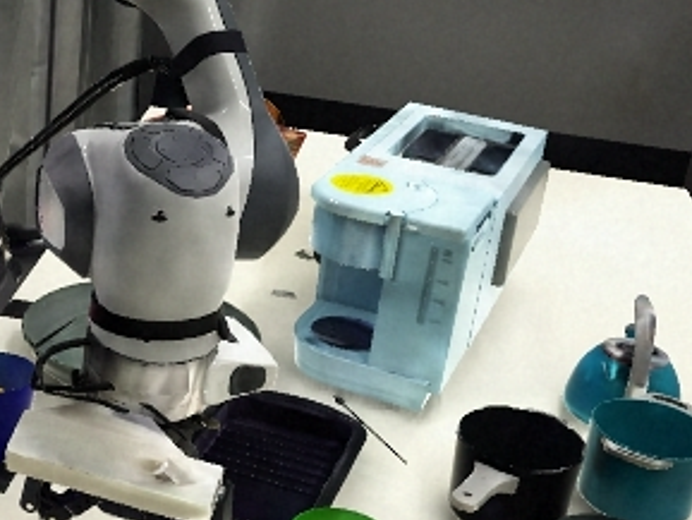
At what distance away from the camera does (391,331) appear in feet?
4.597

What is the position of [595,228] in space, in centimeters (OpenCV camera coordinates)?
(36.7, -4.6, 206.3)

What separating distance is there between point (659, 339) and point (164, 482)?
1006mm

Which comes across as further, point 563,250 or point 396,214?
point 563,250

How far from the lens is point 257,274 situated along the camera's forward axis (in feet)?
5.611

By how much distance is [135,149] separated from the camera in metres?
0.826

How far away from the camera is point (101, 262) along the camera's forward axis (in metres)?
0.851

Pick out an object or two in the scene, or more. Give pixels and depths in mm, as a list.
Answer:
- light blue coffee maker (429, 264): 1365 mm
- teal pot (645, 466): 1232 mm
- black saucepan (504, 499): 1202 mm

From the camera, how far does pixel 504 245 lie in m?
1.557

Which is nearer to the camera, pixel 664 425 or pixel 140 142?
pixel 140 142

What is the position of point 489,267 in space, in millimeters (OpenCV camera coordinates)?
(158, 8, 1531)

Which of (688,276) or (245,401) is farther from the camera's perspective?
(688,276)

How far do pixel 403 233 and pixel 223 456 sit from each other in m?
0.282

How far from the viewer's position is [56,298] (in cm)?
148.5

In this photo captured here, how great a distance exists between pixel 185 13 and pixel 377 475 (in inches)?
20.37

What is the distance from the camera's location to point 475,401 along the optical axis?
4.844 feet

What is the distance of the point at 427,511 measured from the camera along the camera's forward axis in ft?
4.117

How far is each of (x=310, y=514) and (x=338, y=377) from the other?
0.400 meters
